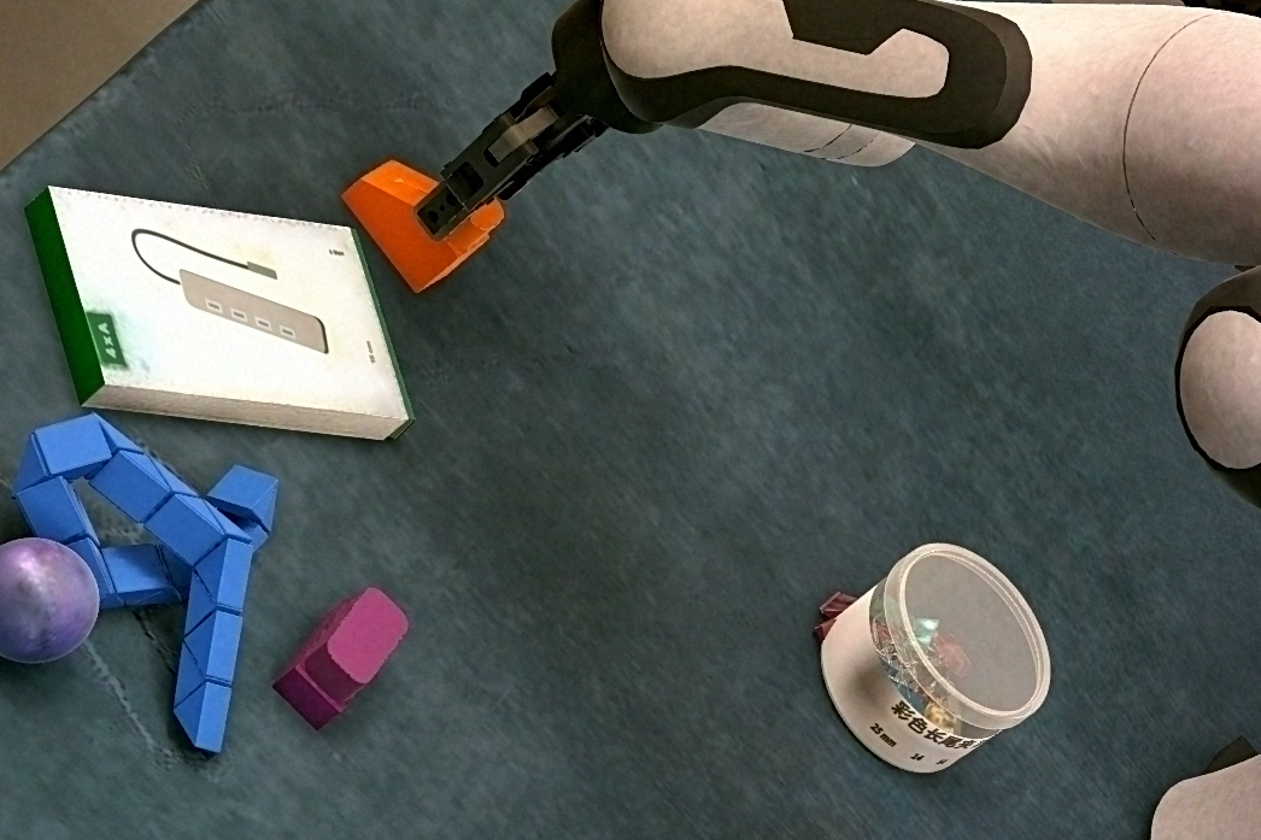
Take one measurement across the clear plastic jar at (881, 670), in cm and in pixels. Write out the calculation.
Actual size ~ 11.0 cm
Edge pixels: (829, 599), (951, 764)
Size in the image = sqrt((951 - 829)**2 + (764 - 599)**2) = 205 px
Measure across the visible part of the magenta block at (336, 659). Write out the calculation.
Actual size ~ 7.2 cm
Edge pixels: (293, 707), (391, 600)
Size in the image = sqrt((391 - 293)**2 + (707 - 600)**2) = 145 px
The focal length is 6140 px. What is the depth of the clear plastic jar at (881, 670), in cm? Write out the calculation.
Distance from the camera = focal length * actual size / size in the image = 6140 * 11.0 / 205 = 329.5 cm
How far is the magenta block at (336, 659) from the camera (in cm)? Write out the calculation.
Distance from the camera = focal length * actual size / size in the image = 6140 * 7.2 / 145 = 304.9 cm
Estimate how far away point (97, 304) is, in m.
2.952
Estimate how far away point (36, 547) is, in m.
2.795
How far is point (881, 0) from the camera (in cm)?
274.9
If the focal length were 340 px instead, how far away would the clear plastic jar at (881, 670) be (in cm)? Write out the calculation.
Distance from the camera = focal length * actual size / size in the image = 340 * 11.0 / 205 = 18.2 cm
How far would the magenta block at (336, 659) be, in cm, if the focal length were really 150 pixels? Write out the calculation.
Distance from the camera = focal length * actual size / size in the image = 150 * 7.2 / 145 = 7.4 cm
